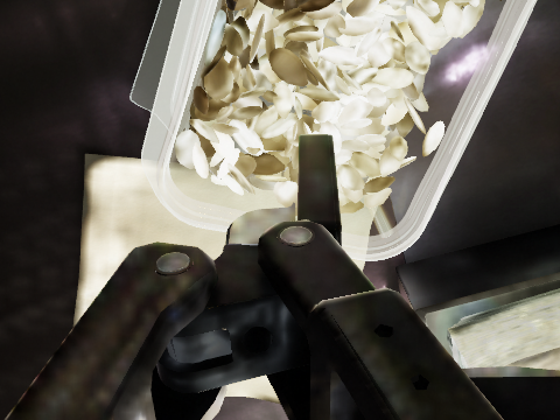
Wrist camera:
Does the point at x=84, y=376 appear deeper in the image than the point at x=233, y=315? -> Nope.
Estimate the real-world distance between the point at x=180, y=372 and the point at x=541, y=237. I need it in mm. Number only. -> 402
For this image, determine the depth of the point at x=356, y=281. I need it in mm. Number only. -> 110
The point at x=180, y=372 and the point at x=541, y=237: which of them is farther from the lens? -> point at x=541, y=237
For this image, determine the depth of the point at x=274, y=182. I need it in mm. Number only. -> 389
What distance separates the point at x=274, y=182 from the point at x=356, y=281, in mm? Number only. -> 280
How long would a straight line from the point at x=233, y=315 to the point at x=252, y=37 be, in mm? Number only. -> 265
